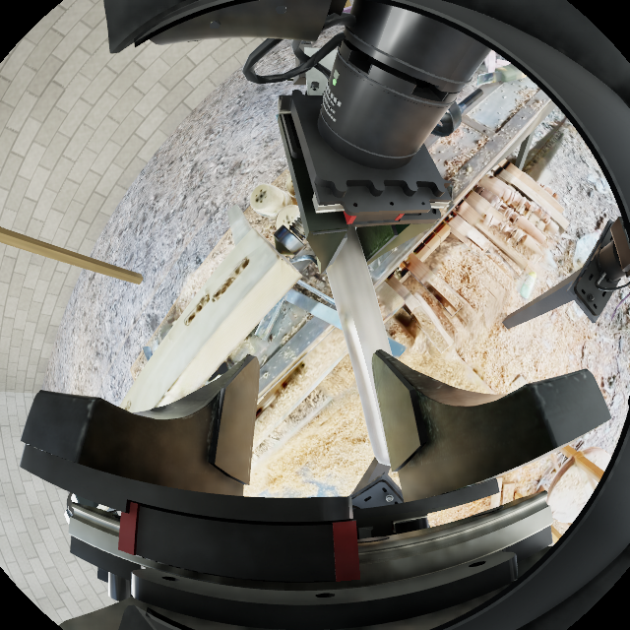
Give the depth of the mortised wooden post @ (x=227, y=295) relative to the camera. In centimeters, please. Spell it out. thirty-four centimetres
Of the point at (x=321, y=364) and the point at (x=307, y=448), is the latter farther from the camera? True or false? true
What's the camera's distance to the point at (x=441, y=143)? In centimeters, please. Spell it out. forty-six centimetres
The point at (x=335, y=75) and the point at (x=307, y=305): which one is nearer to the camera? the point at (x=335, y=75)
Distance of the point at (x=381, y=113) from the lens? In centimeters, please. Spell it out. nine centimetres
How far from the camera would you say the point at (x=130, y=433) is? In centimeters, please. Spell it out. four centimetres
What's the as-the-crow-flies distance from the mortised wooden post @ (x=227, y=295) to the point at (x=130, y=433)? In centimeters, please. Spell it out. thirty-one centimetres
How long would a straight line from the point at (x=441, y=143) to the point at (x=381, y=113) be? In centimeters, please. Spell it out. fifty-two centimetres
